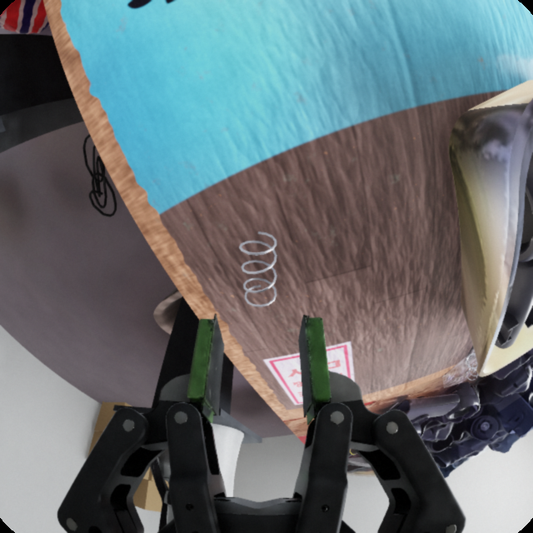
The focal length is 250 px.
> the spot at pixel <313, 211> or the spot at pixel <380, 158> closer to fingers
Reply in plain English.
Pretty sure it's the spot at pixel <313, 211>.
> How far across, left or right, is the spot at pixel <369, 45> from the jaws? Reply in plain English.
Approximately 5.0 cm to the right.
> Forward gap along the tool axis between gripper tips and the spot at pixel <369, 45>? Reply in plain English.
Around 6.3 cm to go.
